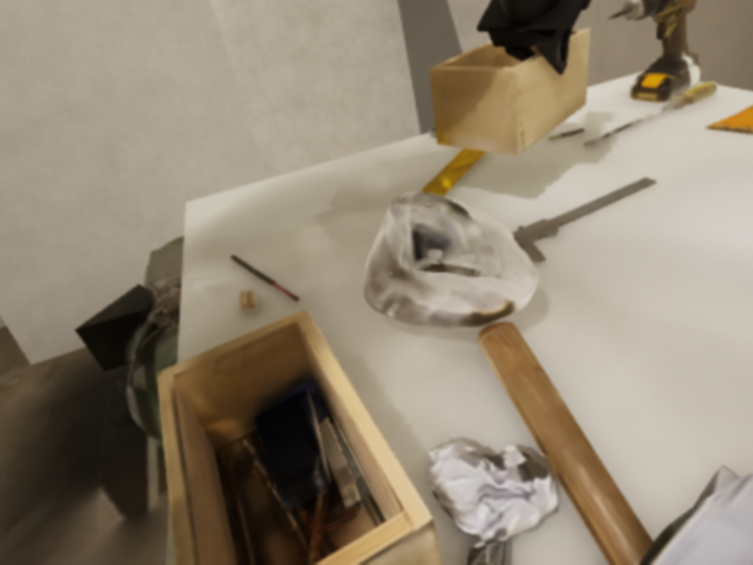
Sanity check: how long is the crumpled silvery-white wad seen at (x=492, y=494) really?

It's 7.4 centimetres long.

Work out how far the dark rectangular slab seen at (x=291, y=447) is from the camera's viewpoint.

The dark rectangular slab seen at (x=291, y=447) sits about 32.2 centimetres away.

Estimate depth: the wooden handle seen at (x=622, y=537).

Maybe 25.0 centimetres.

